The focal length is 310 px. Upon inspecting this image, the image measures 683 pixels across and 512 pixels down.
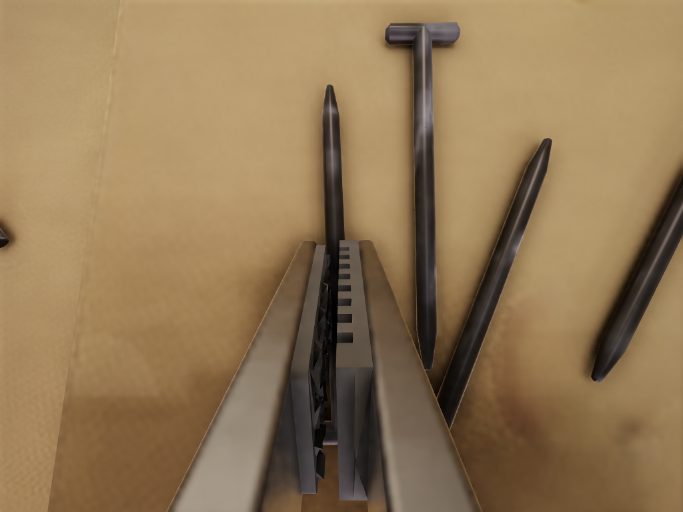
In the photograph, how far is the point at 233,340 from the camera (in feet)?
0.26

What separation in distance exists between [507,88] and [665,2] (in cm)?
5.0

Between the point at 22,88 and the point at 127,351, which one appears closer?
the point at 127,351

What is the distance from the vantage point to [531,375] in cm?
7.5

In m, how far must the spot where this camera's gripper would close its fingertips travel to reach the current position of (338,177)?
0.03

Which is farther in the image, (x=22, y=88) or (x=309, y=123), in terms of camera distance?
(x=22, y=88)

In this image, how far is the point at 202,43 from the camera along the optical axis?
0.293 feet

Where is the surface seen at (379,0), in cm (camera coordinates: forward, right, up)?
(8.9, 1.1, 7.2)

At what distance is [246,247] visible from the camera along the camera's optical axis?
8.2 cm

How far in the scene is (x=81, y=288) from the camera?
0.08m

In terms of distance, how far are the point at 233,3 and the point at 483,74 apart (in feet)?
0.24

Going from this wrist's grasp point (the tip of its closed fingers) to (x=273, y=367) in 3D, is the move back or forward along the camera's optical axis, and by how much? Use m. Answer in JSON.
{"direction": "back", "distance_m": 0.039}

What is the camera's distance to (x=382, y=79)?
0.281 ft

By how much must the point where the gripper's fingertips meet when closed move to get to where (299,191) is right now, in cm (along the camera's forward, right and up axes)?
(1.0, -1.0, 2.5)

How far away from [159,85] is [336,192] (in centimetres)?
6.1

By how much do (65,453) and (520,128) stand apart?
0.14 m

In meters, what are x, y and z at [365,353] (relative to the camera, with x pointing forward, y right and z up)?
(0.036, 0.003, -0.011)

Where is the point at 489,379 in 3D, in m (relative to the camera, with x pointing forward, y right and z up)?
(0.076, 0.036, -0.030)

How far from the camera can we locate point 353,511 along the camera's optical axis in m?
0.07

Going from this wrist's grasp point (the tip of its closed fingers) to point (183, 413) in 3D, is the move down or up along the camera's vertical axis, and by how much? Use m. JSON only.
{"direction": "down", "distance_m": 0.031}

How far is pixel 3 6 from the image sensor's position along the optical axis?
0.461 ft

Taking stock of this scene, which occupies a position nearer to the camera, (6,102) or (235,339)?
(235,339)

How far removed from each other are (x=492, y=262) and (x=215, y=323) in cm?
7.0

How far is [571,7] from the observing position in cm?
8.6

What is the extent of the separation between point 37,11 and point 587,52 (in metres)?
0.22
